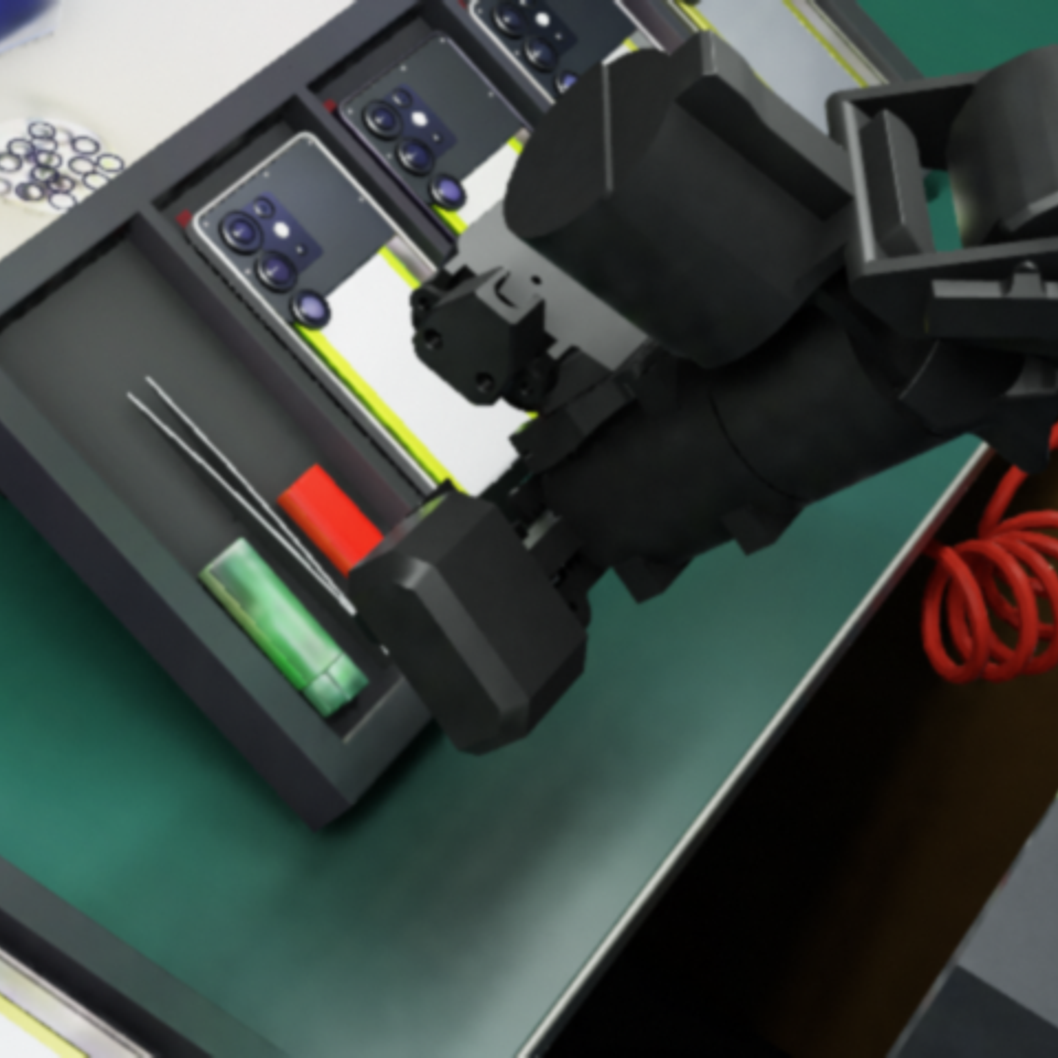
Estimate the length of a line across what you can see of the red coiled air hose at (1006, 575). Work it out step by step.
Actual size ≈ 5.5 cm
Opposite edges: (930, 575), (1057, 575)
Size in pixels = 1057 - 930 = 127 px
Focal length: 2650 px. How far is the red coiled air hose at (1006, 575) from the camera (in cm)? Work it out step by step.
Distance from the camera = focal length * actual size / size in pixels = 2650 * 5.5 / 127 = 114.8 cm
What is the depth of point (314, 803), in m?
0.85
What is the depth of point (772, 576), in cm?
99.4
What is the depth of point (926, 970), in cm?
157.4
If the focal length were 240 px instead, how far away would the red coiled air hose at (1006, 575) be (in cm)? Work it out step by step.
Distance from the camera = focal length * actual size / size in pixels = 240 * 5.5 / 127 = 10.4 cm
